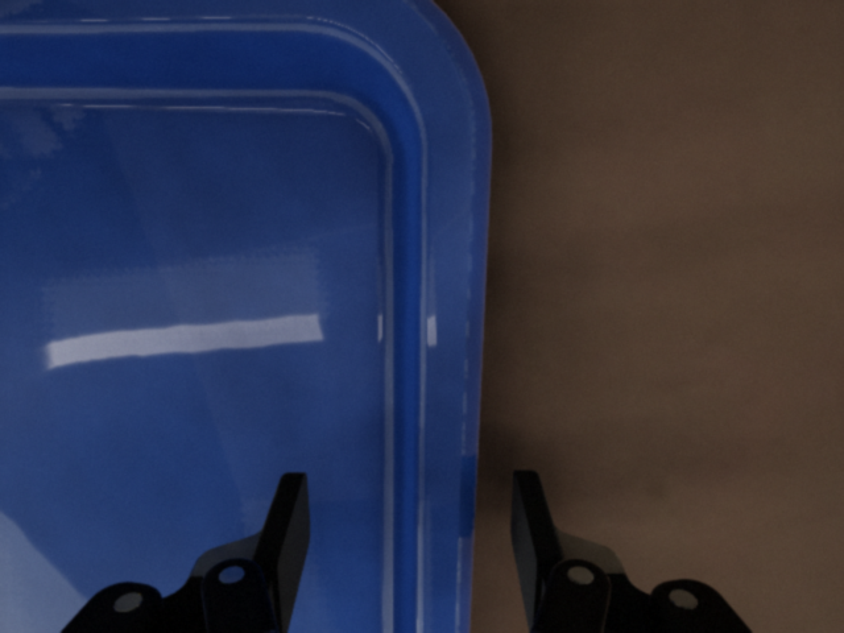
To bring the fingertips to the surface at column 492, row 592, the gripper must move 24 millimetres to the right, 40 millimetres down and 7 millimetres forward.
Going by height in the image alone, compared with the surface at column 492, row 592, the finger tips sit higher.
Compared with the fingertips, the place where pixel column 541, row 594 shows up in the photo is lower.
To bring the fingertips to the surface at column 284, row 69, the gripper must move 29 millimetres to the left, 108 millimetres up and 8 millimetres forward.
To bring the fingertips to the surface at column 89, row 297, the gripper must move 96 millimetres to the left, 45 millimetres up and 34 millimetres forward.
